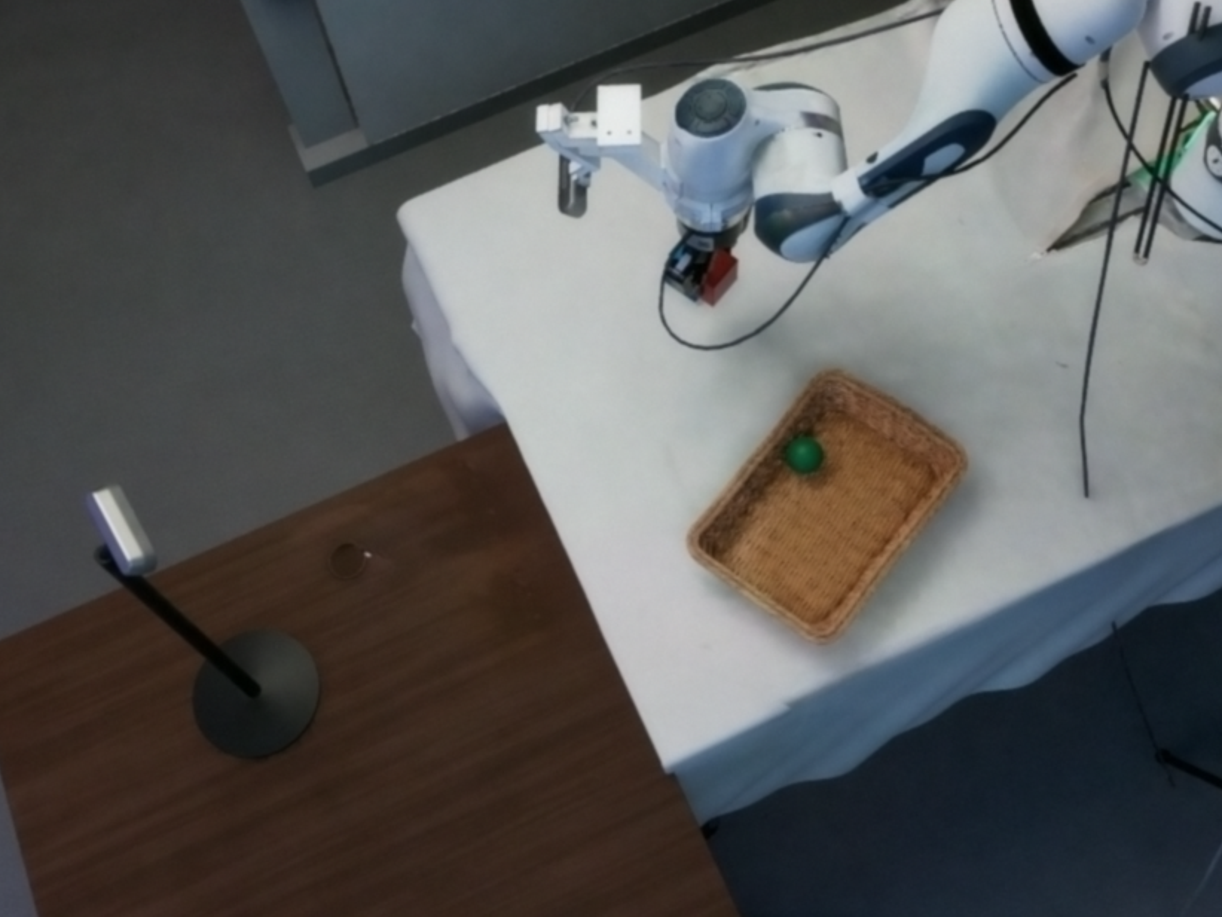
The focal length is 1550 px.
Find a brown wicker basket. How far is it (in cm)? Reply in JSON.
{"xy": [760, 549], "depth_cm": 180.6}
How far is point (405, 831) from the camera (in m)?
1.73
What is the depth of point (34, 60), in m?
3.15
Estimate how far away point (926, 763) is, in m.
2.42
